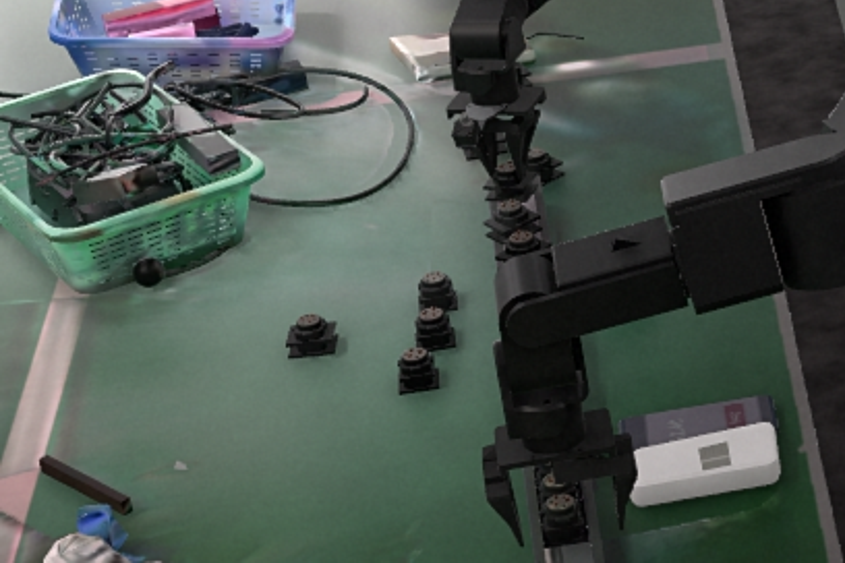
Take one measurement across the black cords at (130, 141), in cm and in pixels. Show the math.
Physical span ≈ 23.5 cm
Edge pixels: (27, 176), (202, 118)
Apparent span = √((202 − 27)² + (176 − 118)²) = 184 px
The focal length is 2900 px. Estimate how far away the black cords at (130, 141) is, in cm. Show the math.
Distance from the camera = focal length × physical span / apparent span = 2900 × 23.5 / 184 = 370.4 cm
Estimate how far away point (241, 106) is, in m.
3.847
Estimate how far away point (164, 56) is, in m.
3.881
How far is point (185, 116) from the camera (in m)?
3.543
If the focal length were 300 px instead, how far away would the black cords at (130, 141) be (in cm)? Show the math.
Distance from the camera = focal length × physical span / apparent span = 300 × 23.5 / 184 = 38.3 cm
